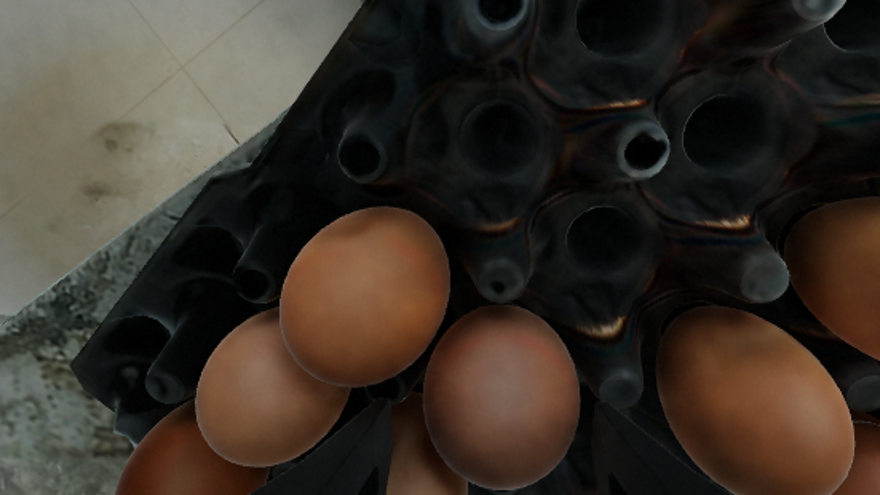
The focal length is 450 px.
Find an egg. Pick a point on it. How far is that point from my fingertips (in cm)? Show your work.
Where the fingertips would meet: pixel (491, 421), depth: about 10.8 cm
Egg: pixel (770, 441), depth: about 9.6 cm
Ahead = object depth - fingertip depth = 9.6 - 10.8 = -1.2 cm
Right of the fingertips: about 5.9 cm
Down from the fingertips: about -0.1 cm
Straight-line distance = sqrt(ahead^2 + right^2 + down^2) = sqrt((-1.2)^2 + 5.9^2 + (-0.1)^2) = 6.0 cm
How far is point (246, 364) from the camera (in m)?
0.10
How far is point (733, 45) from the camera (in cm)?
10.8
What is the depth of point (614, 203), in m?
0.13
